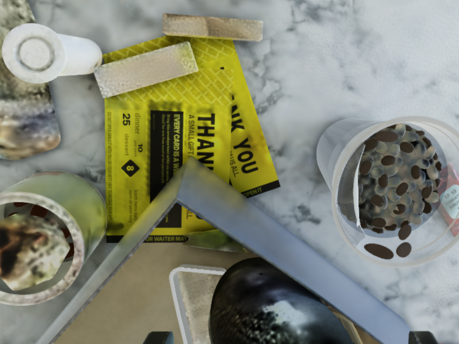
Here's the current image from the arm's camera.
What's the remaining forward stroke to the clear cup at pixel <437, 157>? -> 15.7 centimetres
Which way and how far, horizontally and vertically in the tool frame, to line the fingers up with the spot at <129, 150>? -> 13.3 centimetres to the left, 3.1 centimetres up
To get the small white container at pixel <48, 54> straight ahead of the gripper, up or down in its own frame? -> Up
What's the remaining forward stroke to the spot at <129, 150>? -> 20.9 centimetres
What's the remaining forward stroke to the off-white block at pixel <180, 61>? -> 19.5 centimetres
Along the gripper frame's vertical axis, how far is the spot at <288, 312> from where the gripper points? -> 4.7 centimetres down
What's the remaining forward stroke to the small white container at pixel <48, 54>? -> 12.1 centimetres
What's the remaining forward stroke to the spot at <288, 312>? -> 9.8 centimetres
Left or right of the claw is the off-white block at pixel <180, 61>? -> Left
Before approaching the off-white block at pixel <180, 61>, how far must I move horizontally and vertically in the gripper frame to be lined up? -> 8.5 centimetres to the left, 10.4 centimetres up
